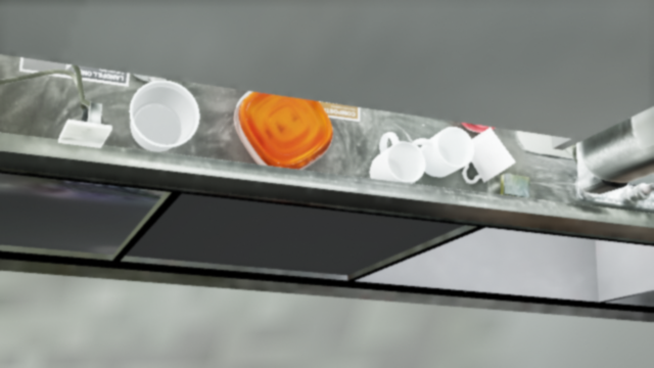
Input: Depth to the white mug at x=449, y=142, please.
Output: 1.83 meters
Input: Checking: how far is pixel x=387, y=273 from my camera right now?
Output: 2.59 meters
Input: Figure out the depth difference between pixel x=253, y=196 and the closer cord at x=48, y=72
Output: 0.23 meters
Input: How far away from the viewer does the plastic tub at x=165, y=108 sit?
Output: 1.68 meters
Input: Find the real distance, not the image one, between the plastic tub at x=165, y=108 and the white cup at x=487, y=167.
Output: 0.62 meters
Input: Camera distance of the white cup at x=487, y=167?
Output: 1.83 meters
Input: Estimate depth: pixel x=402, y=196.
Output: 1.70 meters
